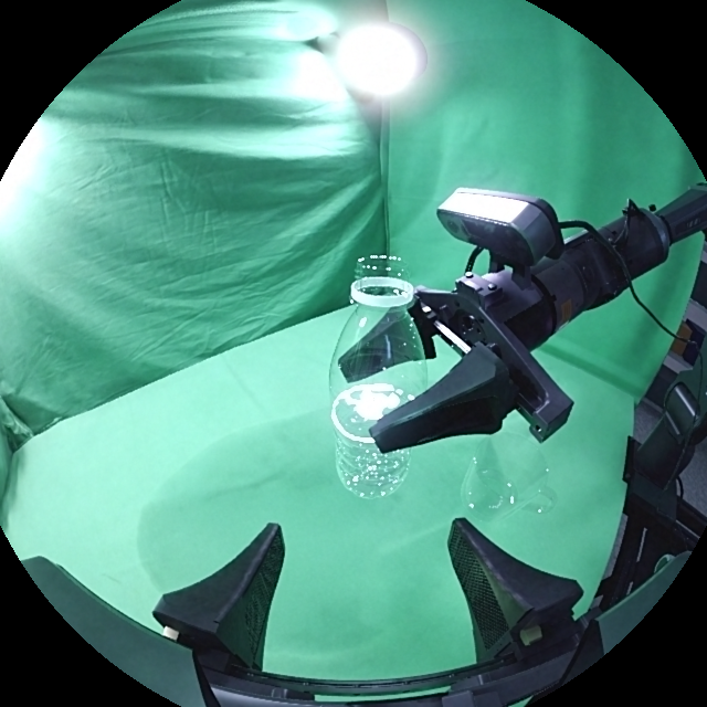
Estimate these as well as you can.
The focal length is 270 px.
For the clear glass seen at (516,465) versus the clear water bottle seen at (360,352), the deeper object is the clear glass.
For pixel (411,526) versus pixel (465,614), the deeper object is pixel (411,526).
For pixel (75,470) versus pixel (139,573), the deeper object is pixel (75,470).
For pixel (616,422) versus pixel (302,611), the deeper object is pixel (616,422).
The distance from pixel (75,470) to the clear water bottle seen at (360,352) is 520 mm.
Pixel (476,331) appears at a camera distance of 161 mm.
